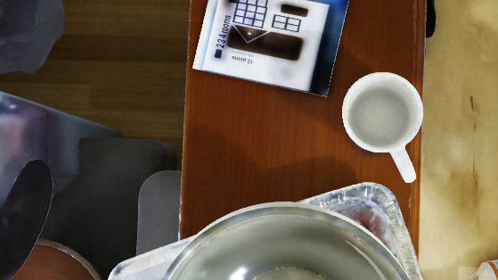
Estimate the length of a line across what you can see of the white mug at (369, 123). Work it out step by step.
Actual size ~ 7.8 cm
Edge pixels: (343, 121), (418, 129)
Size in the image = sqrt((418 - 343)**2 + (129 - 121)**2) = 75 px
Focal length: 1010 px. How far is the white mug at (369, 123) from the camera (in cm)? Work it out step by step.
Distance = focal length * actual size / size in the image = 1010 * 7.8 / 75 = 105.0 cm
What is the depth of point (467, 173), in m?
1.280
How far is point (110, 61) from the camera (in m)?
2.303
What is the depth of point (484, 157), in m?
1.279
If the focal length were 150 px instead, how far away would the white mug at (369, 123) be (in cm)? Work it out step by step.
Distance = focal length * actual size / size in the image = 150 * 7.8 / 75 = 15.6 cm
